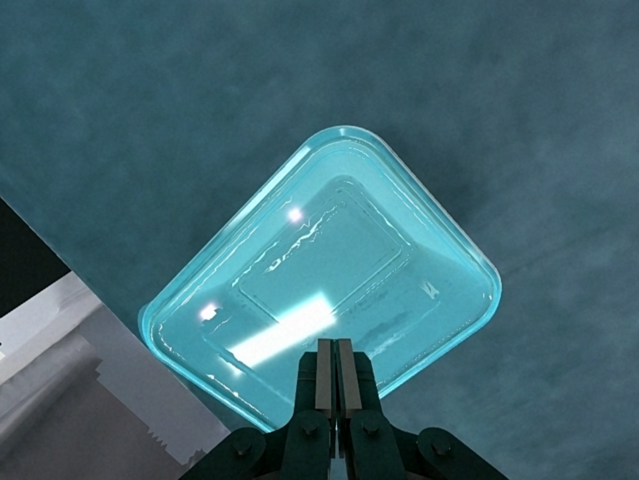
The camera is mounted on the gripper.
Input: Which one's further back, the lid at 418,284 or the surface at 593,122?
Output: Out of the lid at 418,284 and the surface at 593,122, the one further from the camera is the surface at 593,122.
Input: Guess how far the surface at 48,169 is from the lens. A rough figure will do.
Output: In camera coordinates, the surface at 48,169 has a depth of 18 centimeters.
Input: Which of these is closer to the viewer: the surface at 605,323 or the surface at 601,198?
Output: Out of the surface at 605,323 and the surface at 601,198, closest to the camera is the surface at 601,198.
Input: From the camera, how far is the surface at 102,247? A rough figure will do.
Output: The camera is separated from the surface at 102,247 by 20 centimeters.
